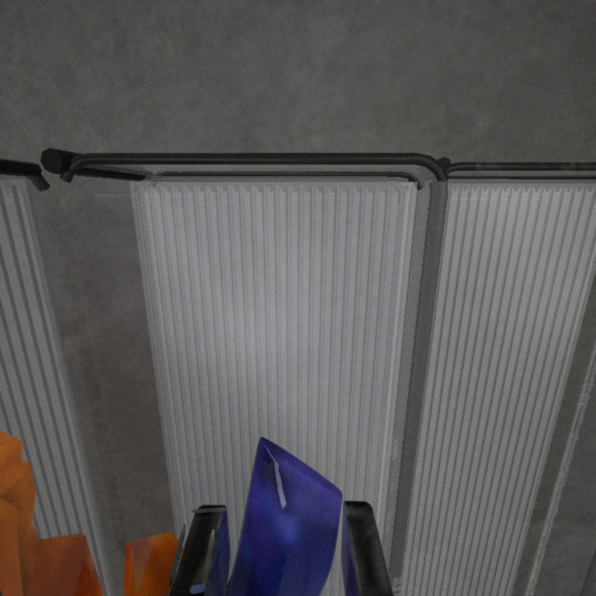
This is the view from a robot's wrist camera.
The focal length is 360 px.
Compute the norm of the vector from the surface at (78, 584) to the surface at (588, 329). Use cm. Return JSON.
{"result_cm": 17.7}

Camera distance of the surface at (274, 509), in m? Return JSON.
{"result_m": 0.113}

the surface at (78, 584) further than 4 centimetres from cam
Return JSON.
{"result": true}

